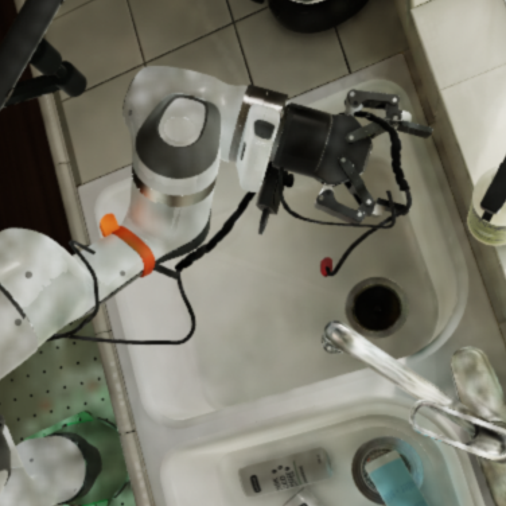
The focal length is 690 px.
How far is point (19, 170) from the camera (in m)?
2.311
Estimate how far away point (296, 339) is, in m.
1.286
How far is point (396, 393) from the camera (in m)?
0.977
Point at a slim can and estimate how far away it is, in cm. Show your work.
Pixel: (253, 474)
Edge pixels: (239, 484), (329, 461)
Span in the image = sqrt((329 - 239)**2 + (484 - 461)**2) = 93 px
Physical span ~ 15.8 cm
Depth = focal length * physical span / span in the image = 690 * 15.8 / 93 = 117.2 cm
